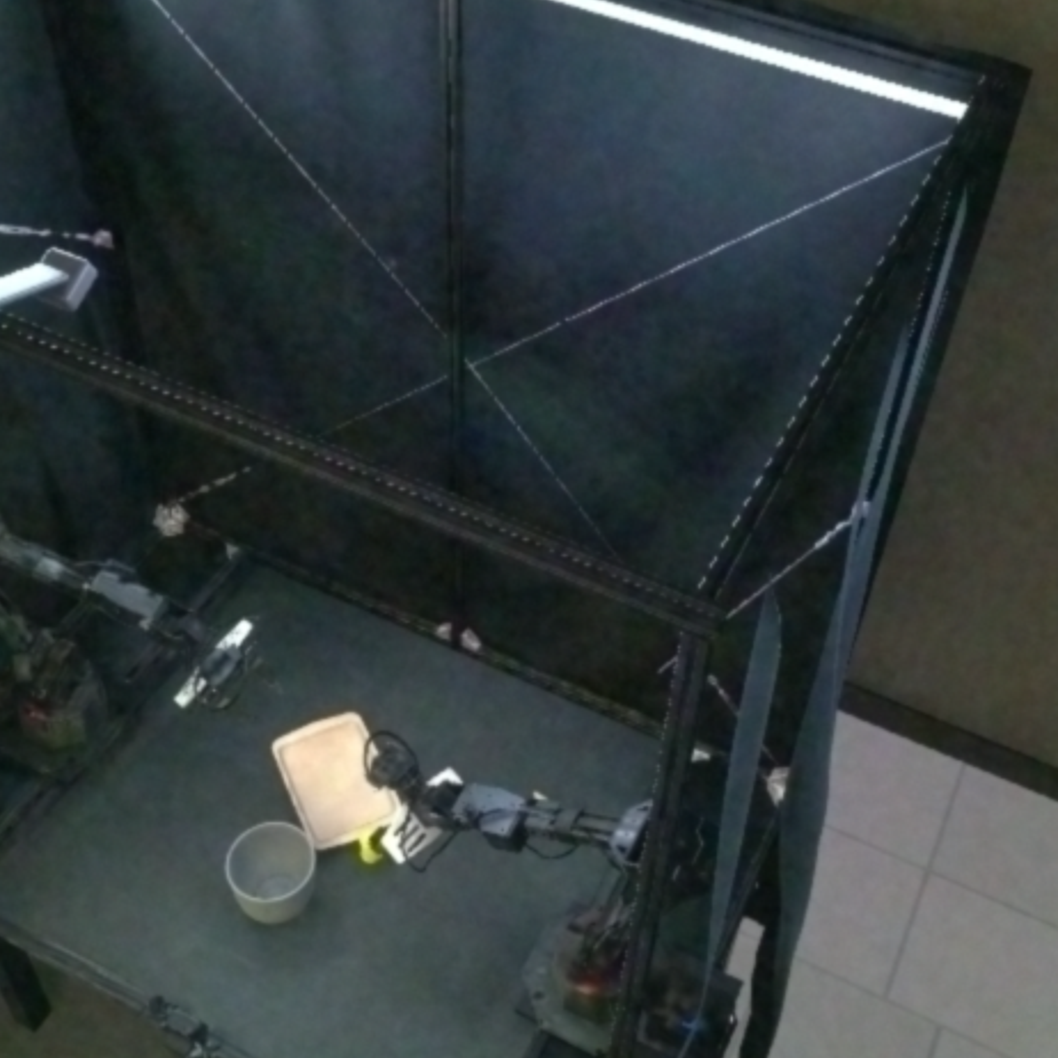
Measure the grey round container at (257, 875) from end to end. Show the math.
Actual size ≈ 13.8 cm
Endpoints: (271, 822), (271, 922)
Size in the image = 922 - 822 = 100 px
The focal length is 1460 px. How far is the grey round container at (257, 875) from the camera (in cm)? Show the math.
Depth = focal length · actual size / size in the image = 1460 · 13.8 / 100 = 201.5 cm
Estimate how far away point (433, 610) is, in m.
2.498
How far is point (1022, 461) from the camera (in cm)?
268.4
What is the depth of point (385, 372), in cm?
214.6
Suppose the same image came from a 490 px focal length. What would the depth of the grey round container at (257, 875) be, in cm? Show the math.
Depth = focal length · actual size / size in the image = 490 · 13.8 / 100 = 67.6 cm
